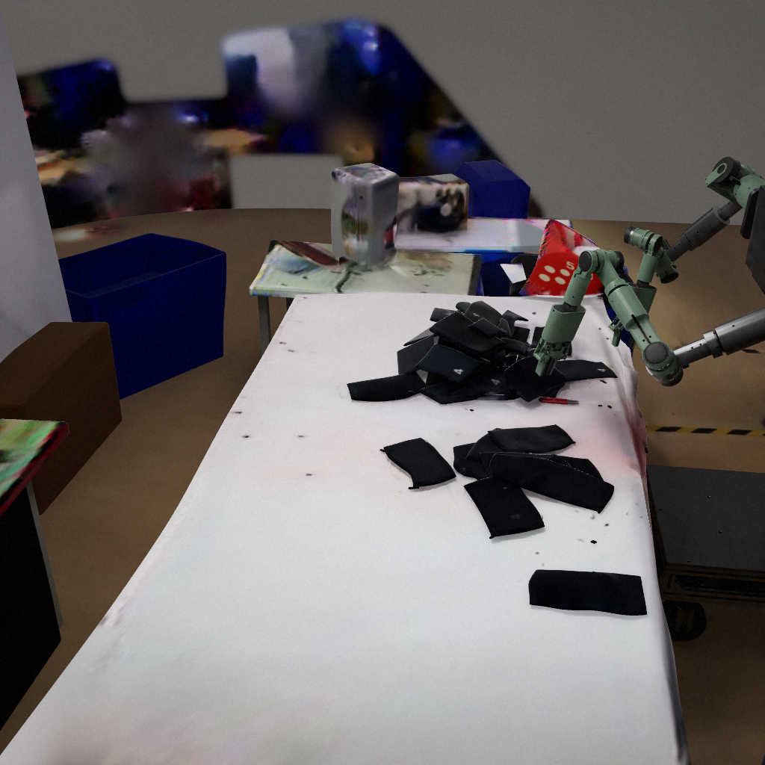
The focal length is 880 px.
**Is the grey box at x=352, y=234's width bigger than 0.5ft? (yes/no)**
Yes

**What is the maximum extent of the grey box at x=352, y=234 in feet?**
~1.5ft

